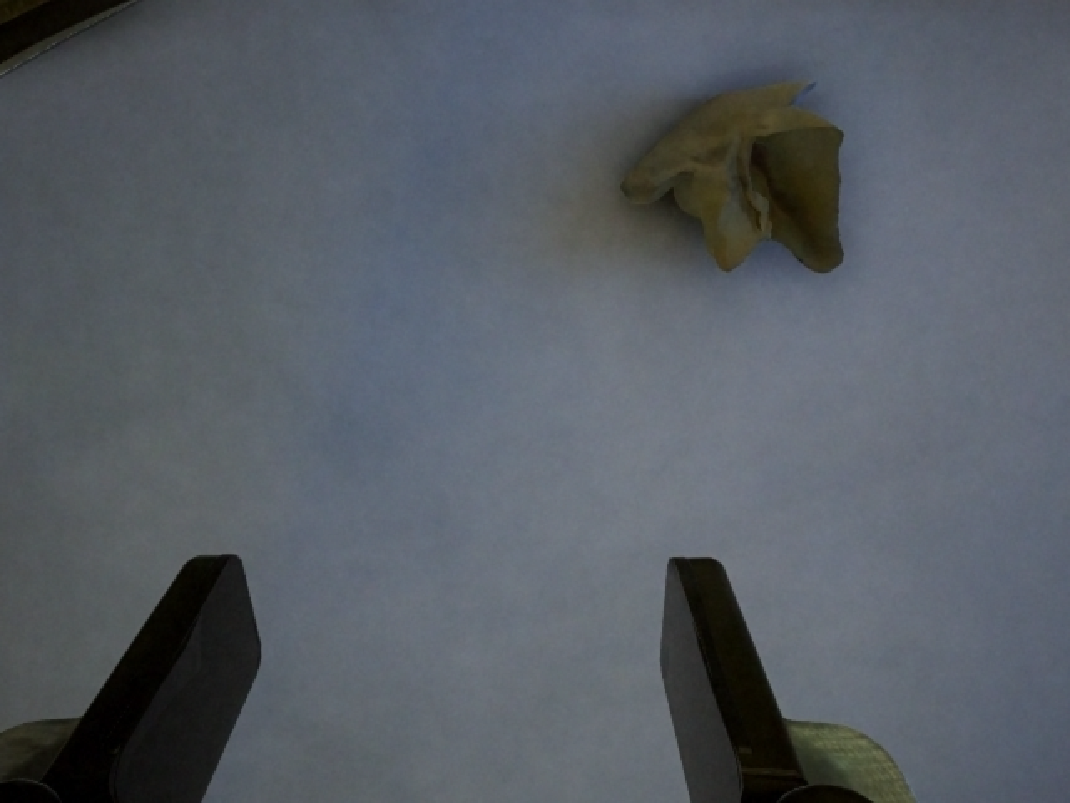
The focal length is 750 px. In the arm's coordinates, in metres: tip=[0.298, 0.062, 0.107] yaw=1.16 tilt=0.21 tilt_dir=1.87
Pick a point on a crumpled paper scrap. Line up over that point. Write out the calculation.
Crumpled paper scrap: pixel (754, 138)
Going straight down, the gripper lands at: (437, 382)
Gap right in the image: about 0.080 m
Gap up in the image: about 0.066 m
Image right, in the arm's axes = (cos(yaw), sin(yaw)) = (cos(1.16), sin(1.16)) = (0.399, 0.917)
Image up, in the arm's axes = (-sin(yaw), cos(yaw)) = (-0.917, 0.399)
Move = gap right * image right + gap up * image up = 0.080 * (0.399, 0.917) + 0.066 * (-0.917, 0.399) = (-0.029, 0.100) m
New position = tip + move = (0.298, 0.062) + (-0.029, 0.100) = (0.269, 0.162) m
Distance to move = sqrt((-0.029)^2 + 0.100^2) = 0.104 m
Lined up before moving (within 0.02 m)? 0.104 >= 0.02, so no
